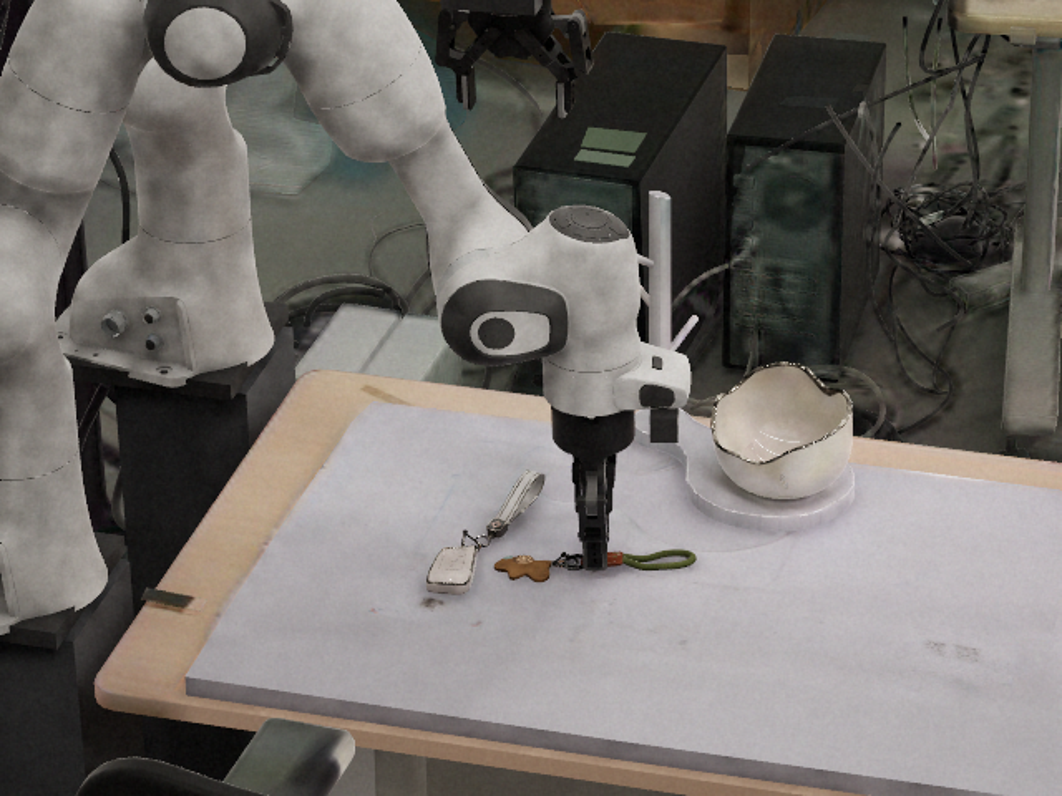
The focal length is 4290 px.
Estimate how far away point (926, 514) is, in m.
4.002
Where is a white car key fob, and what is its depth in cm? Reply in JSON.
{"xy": [447, 571], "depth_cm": 390.4}
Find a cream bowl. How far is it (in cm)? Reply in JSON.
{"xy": [805, 423], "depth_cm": 405.9}
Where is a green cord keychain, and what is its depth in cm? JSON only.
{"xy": [540, 569], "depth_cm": 392.6}
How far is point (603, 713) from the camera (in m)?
3.728
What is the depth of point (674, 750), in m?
3.680
